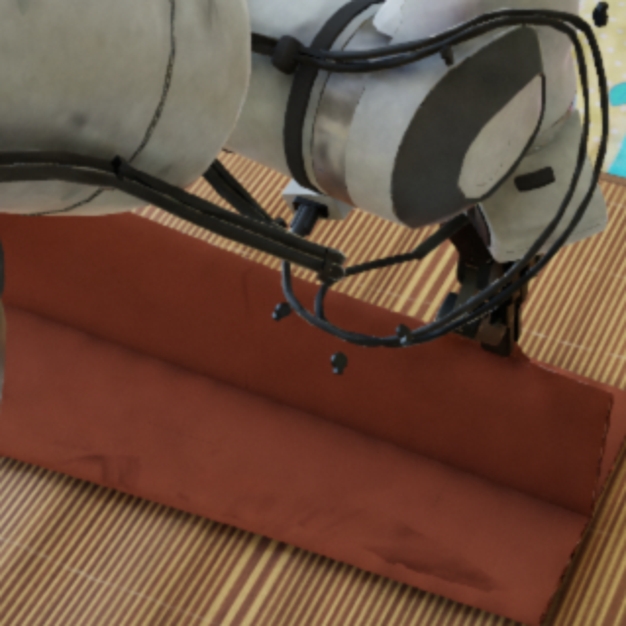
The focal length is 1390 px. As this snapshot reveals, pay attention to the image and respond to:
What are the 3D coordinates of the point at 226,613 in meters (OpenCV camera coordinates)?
(-0.061, 0.213, 0.975)

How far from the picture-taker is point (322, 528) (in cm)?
99.1

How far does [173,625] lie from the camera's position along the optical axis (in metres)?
0.973

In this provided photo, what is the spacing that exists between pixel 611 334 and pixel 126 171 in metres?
0.743

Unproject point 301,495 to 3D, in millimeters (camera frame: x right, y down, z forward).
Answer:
(-9, 134, 1012)

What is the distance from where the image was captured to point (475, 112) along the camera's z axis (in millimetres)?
629

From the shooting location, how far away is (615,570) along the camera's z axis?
952mm

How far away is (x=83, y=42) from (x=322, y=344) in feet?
2.057

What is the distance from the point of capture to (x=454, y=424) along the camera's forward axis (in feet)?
3.228

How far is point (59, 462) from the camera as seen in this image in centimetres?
105.7

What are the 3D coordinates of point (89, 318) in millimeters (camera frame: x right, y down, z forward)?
(-178, 6, 1121)

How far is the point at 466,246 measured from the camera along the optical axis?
81.1 cm

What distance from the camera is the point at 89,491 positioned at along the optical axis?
1.060m

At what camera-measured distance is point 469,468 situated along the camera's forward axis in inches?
39.36
